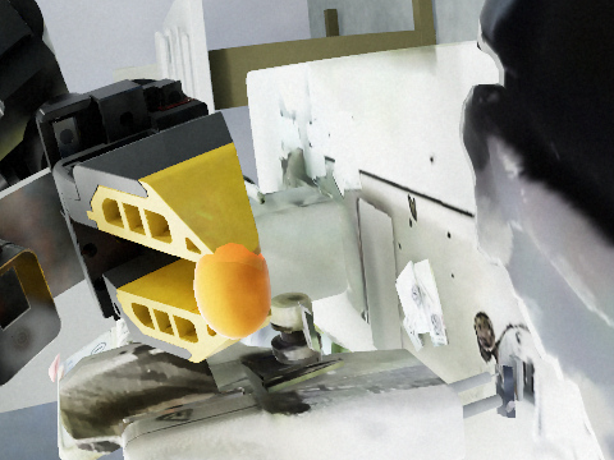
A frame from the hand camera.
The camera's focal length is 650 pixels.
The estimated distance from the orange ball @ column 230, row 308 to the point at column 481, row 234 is 19.4 centimeters.
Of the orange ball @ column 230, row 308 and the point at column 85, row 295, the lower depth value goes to the orange ball @ column 230, row 308.
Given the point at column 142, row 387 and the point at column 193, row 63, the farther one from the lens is the point at column 193, row 63.
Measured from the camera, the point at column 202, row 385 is 31.8 centimeters away.
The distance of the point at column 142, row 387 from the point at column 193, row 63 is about 160.0 centimeters.
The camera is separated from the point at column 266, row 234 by 66.5 centimeters.
